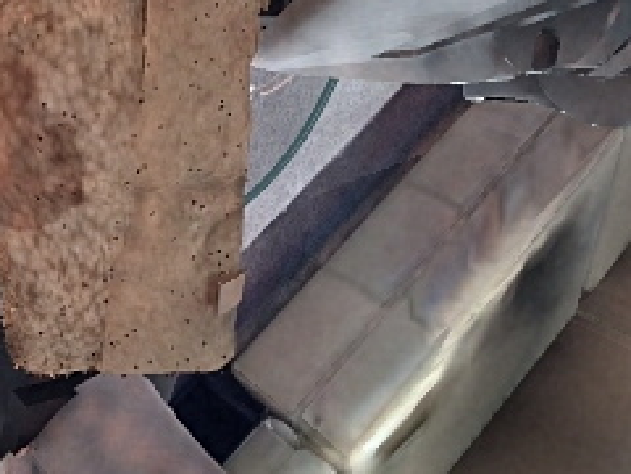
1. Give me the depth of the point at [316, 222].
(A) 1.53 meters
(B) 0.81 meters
(A) 1.53 meters
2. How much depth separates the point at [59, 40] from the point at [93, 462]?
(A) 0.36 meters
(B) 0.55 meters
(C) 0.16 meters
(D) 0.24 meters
(A) 0.36 meters
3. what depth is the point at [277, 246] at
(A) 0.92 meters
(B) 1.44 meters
(B) 1.44 meters
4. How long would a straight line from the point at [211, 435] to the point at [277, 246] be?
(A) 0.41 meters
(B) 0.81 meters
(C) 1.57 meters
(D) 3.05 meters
(A) 0.41 meters
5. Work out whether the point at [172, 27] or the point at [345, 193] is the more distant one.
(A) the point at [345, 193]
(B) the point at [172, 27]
(A) the point at [345, 193]
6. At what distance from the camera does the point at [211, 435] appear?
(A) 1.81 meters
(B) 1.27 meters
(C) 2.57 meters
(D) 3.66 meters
(B) 1.27 meters
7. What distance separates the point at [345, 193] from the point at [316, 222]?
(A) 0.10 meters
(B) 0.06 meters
(A) 0.10 meters
